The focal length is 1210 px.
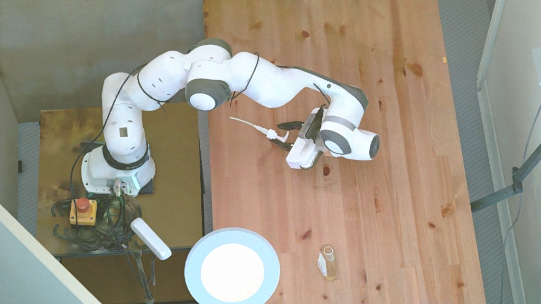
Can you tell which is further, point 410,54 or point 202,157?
point 202,157

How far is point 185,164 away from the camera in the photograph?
3.74m

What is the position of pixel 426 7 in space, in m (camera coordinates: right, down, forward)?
(0.490, -0.457, 3.816)

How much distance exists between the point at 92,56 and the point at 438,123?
49.34 inches

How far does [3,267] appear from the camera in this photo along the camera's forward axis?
104.13 inches

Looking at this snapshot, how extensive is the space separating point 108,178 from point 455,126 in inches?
41.25

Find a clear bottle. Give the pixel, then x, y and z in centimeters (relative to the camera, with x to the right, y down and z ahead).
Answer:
(325,256), at (14.7, 28.3, 326.5)

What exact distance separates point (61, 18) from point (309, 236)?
1.16 m

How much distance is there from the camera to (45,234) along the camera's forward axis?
3.61 meters

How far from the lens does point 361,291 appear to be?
10.981ft

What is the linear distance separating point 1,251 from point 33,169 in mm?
1909

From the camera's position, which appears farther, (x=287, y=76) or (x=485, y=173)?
(x=485, y=173)

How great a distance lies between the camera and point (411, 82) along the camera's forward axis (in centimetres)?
367.9

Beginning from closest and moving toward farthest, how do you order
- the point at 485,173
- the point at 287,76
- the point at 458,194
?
the point at 287,76 → the point at 458,194 → the point at 485,173

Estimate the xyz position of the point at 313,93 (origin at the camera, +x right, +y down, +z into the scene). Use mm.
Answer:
(129, -178, 3664)

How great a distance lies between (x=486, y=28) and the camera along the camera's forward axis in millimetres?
4671

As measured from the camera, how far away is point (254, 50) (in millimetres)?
3742

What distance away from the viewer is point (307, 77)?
3.27 meters
